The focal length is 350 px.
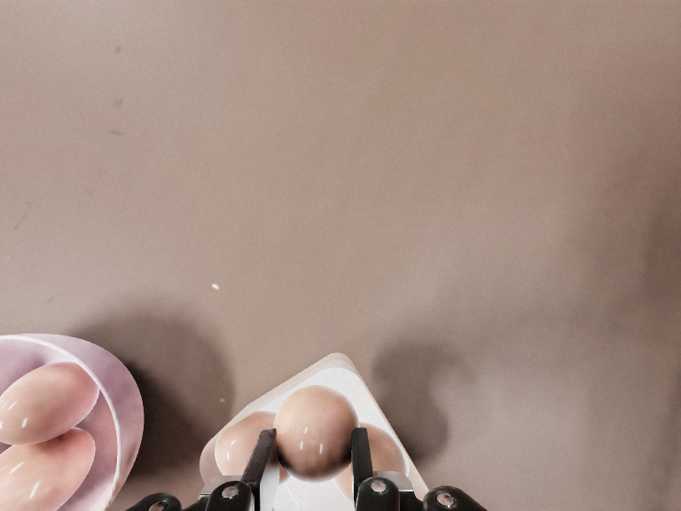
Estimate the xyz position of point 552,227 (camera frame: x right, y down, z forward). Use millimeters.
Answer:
(140, -18, 227)

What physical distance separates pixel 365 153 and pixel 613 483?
26.7cm

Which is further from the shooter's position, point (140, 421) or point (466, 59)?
point (466, 59)

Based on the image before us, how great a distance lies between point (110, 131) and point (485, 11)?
0.26m

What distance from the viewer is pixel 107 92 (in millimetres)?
230

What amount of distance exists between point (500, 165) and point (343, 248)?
0.386 ft

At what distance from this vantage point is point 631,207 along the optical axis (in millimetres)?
228

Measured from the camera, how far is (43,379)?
0.610ft

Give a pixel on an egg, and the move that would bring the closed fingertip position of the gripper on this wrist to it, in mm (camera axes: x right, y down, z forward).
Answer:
[320,444], offset (3, -12, -15)

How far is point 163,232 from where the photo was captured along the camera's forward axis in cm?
22.8

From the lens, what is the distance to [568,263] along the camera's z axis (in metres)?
0.23

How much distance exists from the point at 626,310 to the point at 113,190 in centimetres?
34.7

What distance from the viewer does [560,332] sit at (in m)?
0.23

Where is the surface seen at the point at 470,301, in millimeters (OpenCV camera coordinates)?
(85, 30, 226)

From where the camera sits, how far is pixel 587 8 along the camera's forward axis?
23.1cm

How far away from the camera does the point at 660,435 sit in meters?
0.22

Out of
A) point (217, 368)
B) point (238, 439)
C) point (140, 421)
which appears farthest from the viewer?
point (217, 368)

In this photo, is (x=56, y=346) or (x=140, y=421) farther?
(x=140, y=421)
